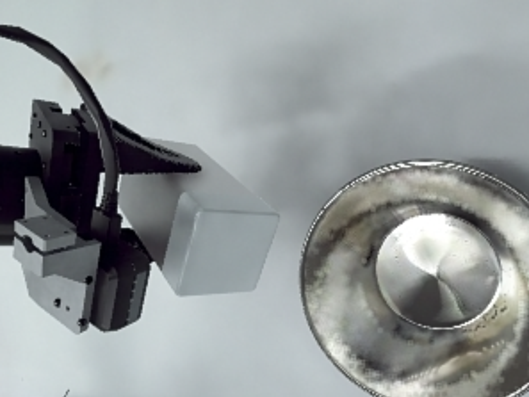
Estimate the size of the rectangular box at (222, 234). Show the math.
True span ≈ 6.3 cm
Edge pixels: (208, 295), (232, 196)
Span in pixels = √((232 − 208)² + (295 − 196)²) = 102 px
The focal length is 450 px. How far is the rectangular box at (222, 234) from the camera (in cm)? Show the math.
Distance from the camera = focal length × true span ÷ span in pixels = 450 × 6.3 ÷ 102 = 27.8 cm
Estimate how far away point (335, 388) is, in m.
0.408
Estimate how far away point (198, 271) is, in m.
0.267
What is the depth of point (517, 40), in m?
0.291
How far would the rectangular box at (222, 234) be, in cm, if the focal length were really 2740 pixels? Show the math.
Distance from the camera = focal length × true span ÷ span in pixels = 2740 × 6.3 ÷ 102 = 169.2 cm
